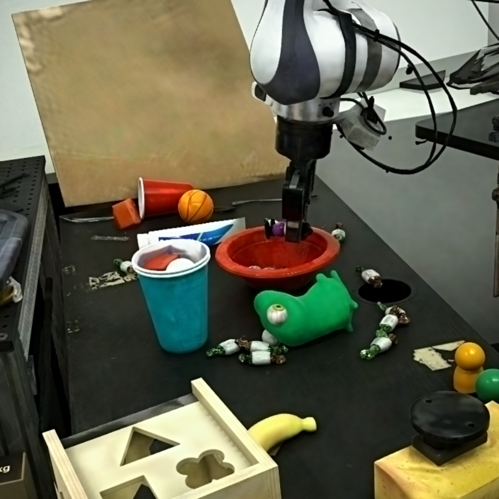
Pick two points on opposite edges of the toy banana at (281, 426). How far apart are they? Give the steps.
Real size ≈ 2.6 cm
Edges: (276, 415), (287, 439)
Size in pixels = √((287 − 276)² + (439 − 415)²) = 26 px
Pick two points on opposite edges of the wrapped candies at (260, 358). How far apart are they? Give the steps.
Real size ≈ 5.6 cm
Edges: (238, 358), (285, 358)
Size in pixels = 285 − 238 = 47 px
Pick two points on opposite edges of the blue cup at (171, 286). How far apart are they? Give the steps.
Real size ≈ 14.3 cm
Edges: (171, 239), (171, 352)
Size in pixels = 352 − 239 = 113 px
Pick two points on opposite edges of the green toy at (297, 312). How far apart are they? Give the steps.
Real size ≈ 11.6 cm
Edges: (261, 322), (350, 298)
Size in pixels = √((350 − 261)² + (322 − 298)²) = 92 px
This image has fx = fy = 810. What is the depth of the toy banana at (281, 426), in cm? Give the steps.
Depth = focal length × real size / size in pixels = 810 × 2.6 / 26 = 81.0 cm
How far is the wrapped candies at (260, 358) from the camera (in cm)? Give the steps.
Depth = focal length × real size / size in pixels = 810 × 5.6 / 47 = 96.5 cm
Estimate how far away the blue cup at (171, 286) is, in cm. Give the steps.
Depth = focal length × real size / size in pixels = 810 × 14.3 / 113 = 102.5 cm
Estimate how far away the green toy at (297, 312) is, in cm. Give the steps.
Depth = focal length × real size / size in pixels = 810 × 11.6 / 92 = 102.1 cm
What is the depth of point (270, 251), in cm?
121.8
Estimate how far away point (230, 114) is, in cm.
163.1
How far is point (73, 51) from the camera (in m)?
1.542
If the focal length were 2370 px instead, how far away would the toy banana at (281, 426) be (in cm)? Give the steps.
Depth = focal length × real size / size in pixels = 2370 × 2.6 / 26 = 237.0 cm
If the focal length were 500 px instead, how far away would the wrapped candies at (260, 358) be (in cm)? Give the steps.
Depth = focal length × real size / size in pixels = 500 × 5.6 / 47 = 59.6 cm
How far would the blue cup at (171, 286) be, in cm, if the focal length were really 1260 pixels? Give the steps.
Depth = focal length × real size / size in pixels = 1260 × 14.3 / 113 = 159.5 cm
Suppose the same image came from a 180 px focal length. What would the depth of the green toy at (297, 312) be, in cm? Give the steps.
Depth = focal length × real size / size in pixels = 180 × 11.6 / 92 = 22.7 cm
